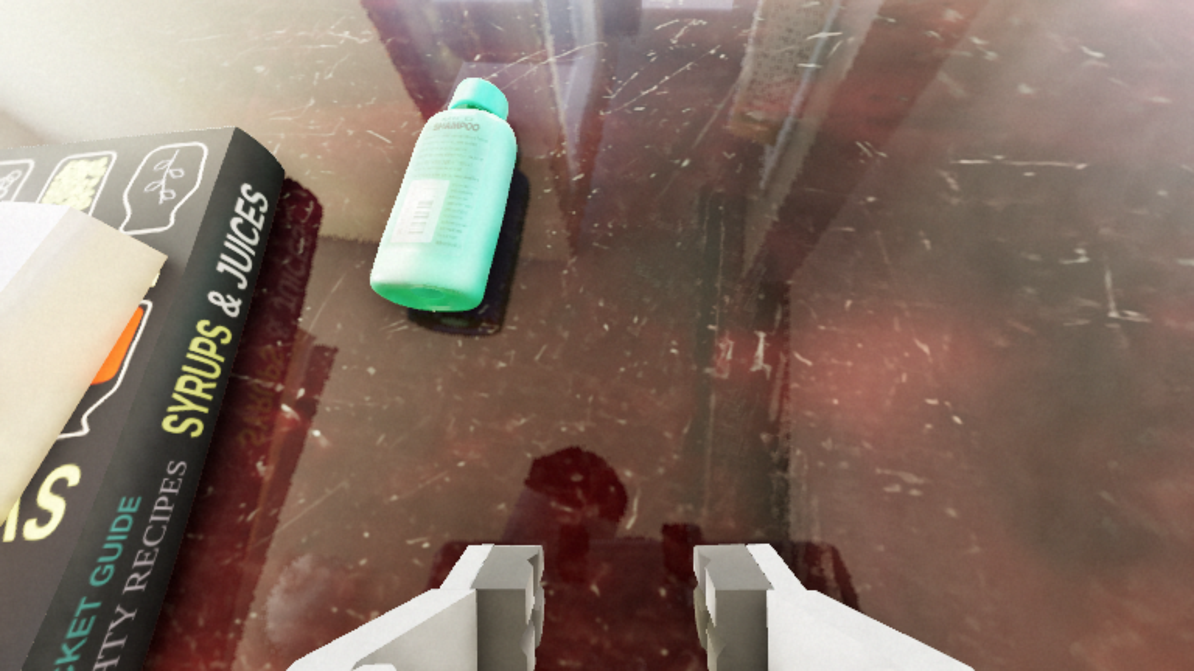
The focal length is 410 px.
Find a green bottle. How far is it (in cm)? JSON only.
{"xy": [454, 249], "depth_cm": 13.6}
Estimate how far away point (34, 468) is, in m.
0.11
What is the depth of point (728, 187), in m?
0.17
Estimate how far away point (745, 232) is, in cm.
15.8
